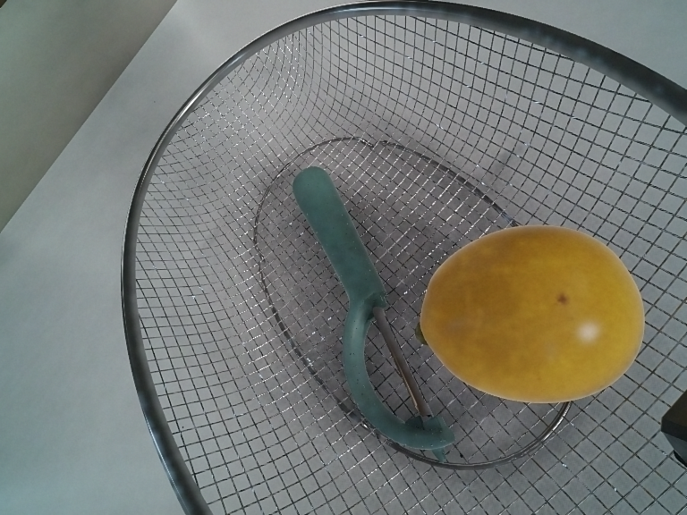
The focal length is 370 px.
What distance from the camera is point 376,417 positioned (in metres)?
0.149

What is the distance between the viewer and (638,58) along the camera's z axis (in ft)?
0.607

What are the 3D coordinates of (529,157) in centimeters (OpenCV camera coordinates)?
(9.7, -5.2, 19.1)

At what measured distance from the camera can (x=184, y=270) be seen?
27.7 centimetres

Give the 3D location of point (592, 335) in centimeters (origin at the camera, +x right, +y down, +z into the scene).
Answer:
(6.4, 2.0, 9.5)

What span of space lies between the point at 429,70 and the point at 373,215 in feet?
0.363

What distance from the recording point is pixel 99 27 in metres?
0.634

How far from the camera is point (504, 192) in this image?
190mm

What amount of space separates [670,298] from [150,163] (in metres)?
0.270

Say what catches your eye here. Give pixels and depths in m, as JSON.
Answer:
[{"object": "yellow lemon", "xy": [546, 347], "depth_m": 0.097}, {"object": "silver wire mesh basket", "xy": [538, 33], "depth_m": 0.135}, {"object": "teal green peeler", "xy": [341, 231], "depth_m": 0.186}]

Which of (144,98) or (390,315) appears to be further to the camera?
(144,98)

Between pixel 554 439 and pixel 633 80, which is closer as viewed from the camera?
pixel 633 80

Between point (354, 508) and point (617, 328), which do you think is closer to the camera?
point (617, 328)

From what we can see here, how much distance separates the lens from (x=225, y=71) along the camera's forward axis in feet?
0.761

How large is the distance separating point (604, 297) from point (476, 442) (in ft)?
0.294

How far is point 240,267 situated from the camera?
0.829 feet

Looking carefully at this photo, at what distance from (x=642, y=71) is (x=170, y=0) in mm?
629

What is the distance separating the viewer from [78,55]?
2.054ft
